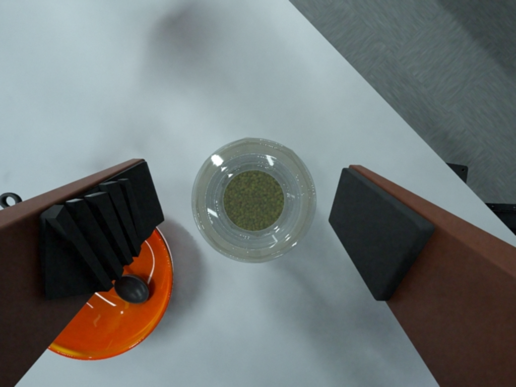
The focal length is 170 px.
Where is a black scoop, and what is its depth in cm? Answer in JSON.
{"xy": [129, 284], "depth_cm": 25.7}
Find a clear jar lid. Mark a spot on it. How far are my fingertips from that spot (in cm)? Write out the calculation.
Where the fingertips would meet: pixel (247, 193), depth ≈ 7.0 cm
Clear jar lid: pixel (249, 212), depth ≈ 10.2 cm
Forward = object depth − fingertip depth = 10.2 − 7.0 = 3.2 cm
Right of the fingertips ≈ -0.1 cm
Down from the fingertips ≈ 1.1 cm
Distance = √(forward² + right² + down²) = √(3.2² + (-0.1)² + 1.1²) = 3.4 cm
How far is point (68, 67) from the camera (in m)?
0.282
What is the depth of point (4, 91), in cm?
28.1
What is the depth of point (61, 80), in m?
0.281
